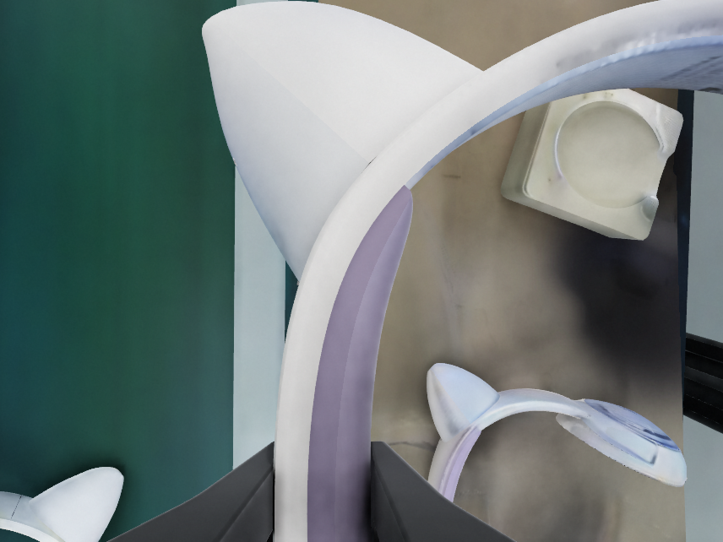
How far apart sideways are the gripper tips and the off-white block near (617, 166), and in what direction? Use a full sentence.
To line the gripper up with the off-white block near (617, 166), it needs to move 22.0 cm right.
What vertical offset, in the gripper frame, lies between the off-white block near (617, 166) and the gripper's approach axis? Use a full sentence.
From the hand camera's perspective, the off-white block near (617, 166) is offset from the gripper centerline by 4.4 cm up.
How far does the hand need to go straight ahead to be even with the off-white block near (617, 166)? Use a full sentence.
Along where the gripper points, the separation between its tips and the off-white block near (617, 166) is 31.0 cm.
